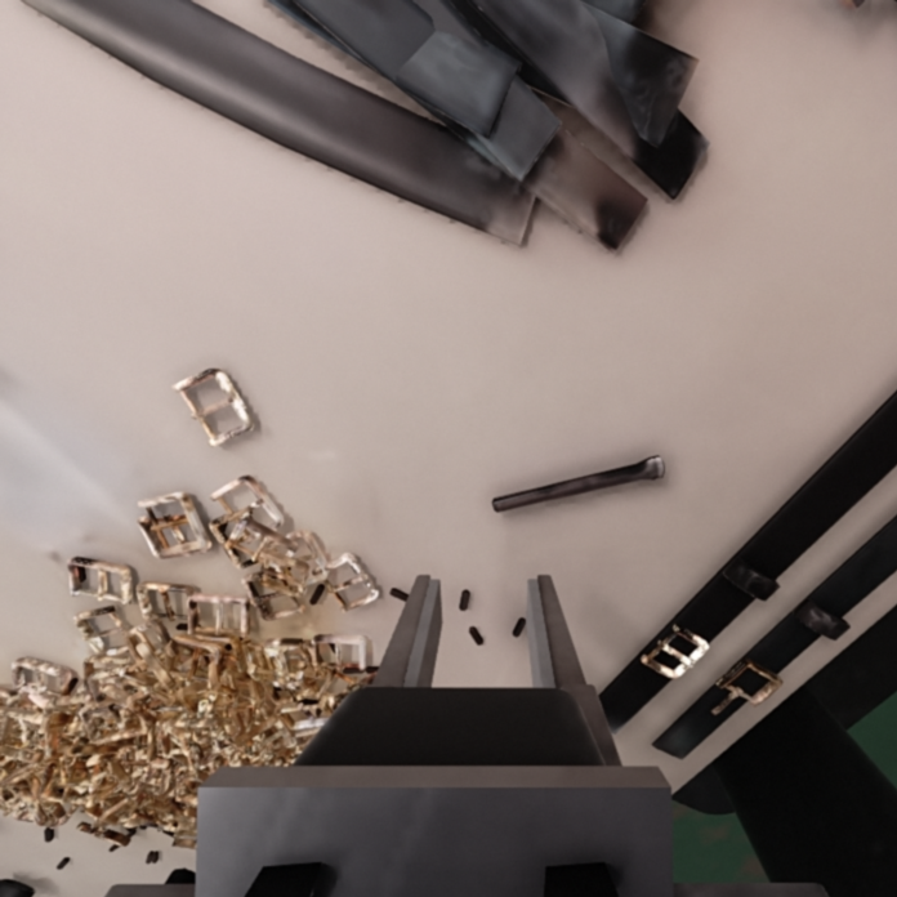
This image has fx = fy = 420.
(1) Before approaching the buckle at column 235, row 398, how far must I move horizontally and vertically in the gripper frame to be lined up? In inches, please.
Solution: left by 3.5 inches / up by 2.3 inches
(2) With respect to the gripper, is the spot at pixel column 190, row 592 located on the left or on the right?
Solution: left
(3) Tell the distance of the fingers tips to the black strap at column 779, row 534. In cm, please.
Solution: 12.1 centimeters
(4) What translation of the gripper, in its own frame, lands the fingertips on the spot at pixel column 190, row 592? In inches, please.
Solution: left by 4.9 inches / down by 0.9 inches / forward by 1.5 inches
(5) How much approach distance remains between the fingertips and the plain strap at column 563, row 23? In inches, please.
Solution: 1.1 inches
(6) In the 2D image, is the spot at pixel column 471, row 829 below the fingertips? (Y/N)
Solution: Y
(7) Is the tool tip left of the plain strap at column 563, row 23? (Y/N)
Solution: Y
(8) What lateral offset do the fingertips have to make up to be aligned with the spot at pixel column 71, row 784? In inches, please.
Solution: left by 8.2 inches
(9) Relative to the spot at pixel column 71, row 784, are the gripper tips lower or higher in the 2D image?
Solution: higher
